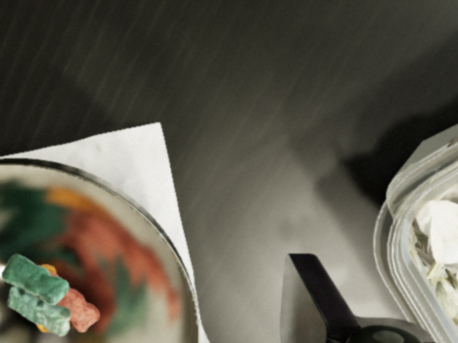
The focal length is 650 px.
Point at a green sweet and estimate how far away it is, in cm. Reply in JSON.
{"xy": [56, 291], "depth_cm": 25.4}
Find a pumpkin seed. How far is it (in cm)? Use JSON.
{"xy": [454, 255], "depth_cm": 23.7}
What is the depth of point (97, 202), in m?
0.25
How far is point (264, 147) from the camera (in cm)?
26.3
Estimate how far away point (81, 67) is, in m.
0.25
